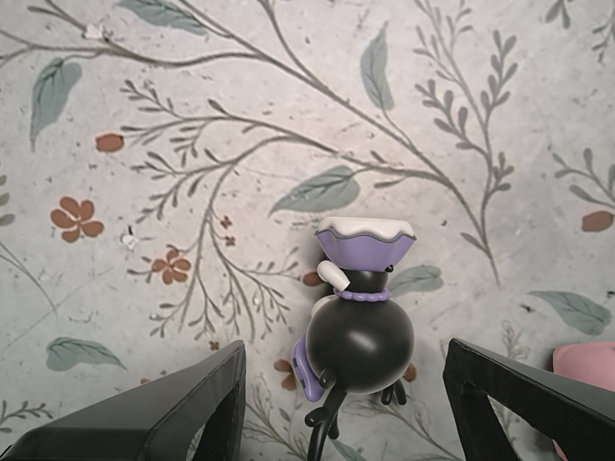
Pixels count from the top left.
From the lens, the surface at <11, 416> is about 153 mm away.
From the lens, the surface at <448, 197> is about 142 mm away.
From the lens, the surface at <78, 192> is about 141 mm away.
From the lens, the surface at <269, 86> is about 136 mm away.
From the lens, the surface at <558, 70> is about 136 mm away.
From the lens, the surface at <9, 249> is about 143 mm away.
